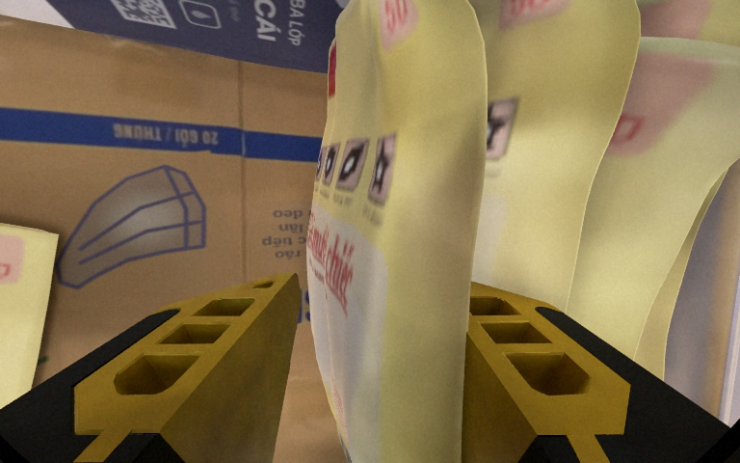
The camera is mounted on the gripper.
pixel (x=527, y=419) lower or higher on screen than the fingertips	lower
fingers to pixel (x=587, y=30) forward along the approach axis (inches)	0.5
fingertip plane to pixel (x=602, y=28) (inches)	0.4
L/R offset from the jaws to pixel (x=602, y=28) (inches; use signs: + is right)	+2.3
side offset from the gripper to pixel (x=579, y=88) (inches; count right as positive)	+2.2
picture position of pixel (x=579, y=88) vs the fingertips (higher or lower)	higher
